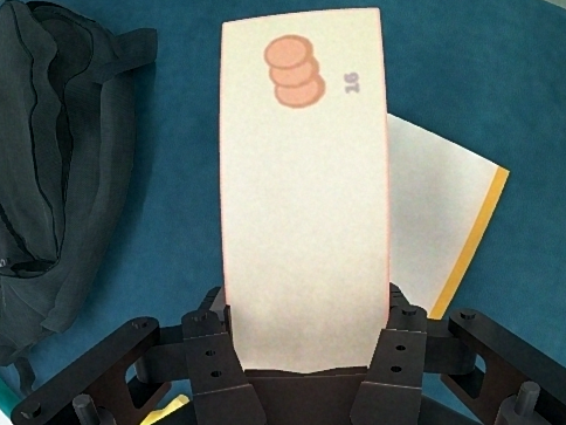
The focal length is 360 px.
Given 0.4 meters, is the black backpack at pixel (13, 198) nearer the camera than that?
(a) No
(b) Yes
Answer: b
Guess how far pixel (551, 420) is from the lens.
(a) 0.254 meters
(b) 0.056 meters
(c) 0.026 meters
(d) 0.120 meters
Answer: b
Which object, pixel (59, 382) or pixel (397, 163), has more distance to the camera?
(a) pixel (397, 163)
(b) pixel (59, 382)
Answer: a
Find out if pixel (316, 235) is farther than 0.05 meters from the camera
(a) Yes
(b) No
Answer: a
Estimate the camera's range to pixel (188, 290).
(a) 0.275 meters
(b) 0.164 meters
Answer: a
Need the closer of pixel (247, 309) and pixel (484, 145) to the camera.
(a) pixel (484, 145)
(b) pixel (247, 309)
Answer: b
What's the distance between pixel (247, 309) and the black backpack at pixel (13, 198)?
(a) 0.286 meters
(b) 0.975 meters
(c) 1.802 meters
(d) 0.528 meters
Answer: a
